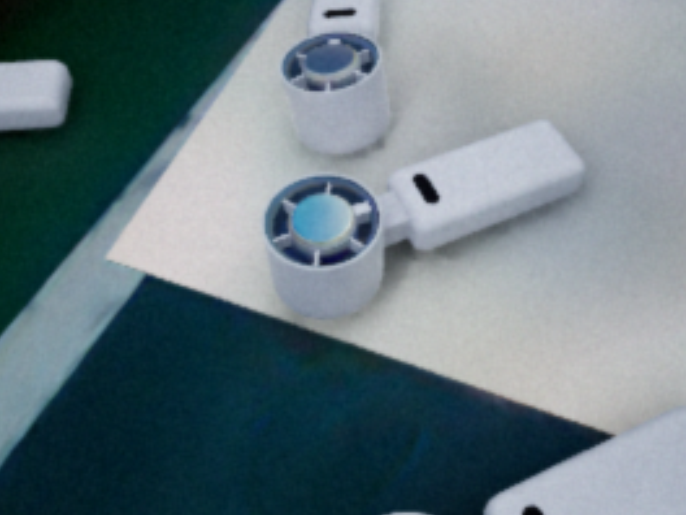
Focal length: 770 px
<question>Less than 1000mm from the camera: is that where the surface at (315,157) is?
A. No
B. Yes</question>
<answer>B.</answer>
<question>Tell me how far into the scene the surface at (224,29) sits, measured from the camera.
A. 1204mm
B. 797mm
C. 1819mm
D. 528mm</question>
<answer>D.</answer>
<question>From this vantage point, how far off is the surface at (190,446)?
A. 216mm
B. 1165mm
C. 664mm
D. 379mm</question>
<answer>D.</answer>
<question>How far does the surface at (326,425) lie from the point of view of this shot?
A. 371mm
B. 214mm</question>
<answer>A.</answer>
<question>For the log: distance between the surface at (466,178) and the surface at (326,425)?
A. 263mm
B. 136mm</question>
<answer>B.</answer>
<question>Report the depth value at the surface at (471,6).
A. 951mm
B. 492mm
C. 1838mm
D. 255mm</question>
<answer>B.</answer>
<question>From the camera, how far is the surface at (466,178)?
A. 731mm
B. 382mm</question>
<answer>B.</answer>
